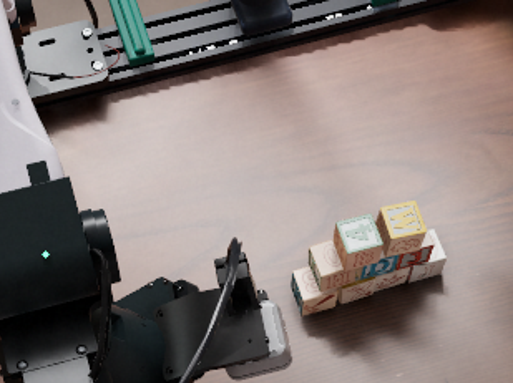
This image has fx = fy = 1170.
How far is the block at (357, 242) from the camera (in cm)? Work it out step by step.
Real span ≈ 3.8 cm
Opposite edges: (351, 218), (364, 264)
Span in the image = √((364 - 351)² + (264 - 218)²) = 48 px
Distance from the camera = focal length · real span / span in the image = 1170 · 3.8 / 48 = 92.6 cm
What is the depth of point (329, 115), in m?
1.057
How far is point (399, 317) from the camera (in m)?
0.971
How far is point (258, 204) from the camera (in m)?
1.020
